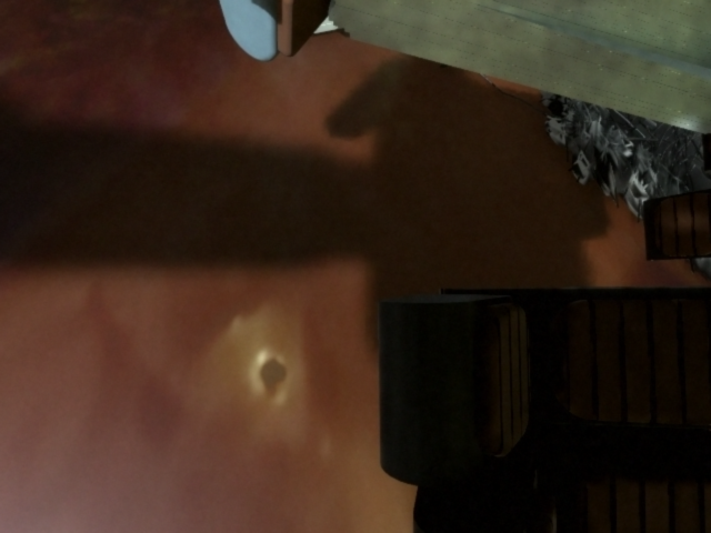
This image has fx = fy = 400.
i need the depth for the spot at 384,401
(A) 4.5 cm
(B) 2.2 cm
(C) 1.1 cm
A

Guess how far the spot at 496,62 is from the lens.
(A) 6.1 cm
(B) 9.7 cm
B

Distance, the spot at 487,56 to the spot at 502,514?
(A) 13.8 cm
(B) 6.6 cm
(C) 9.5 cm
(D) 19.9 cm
C

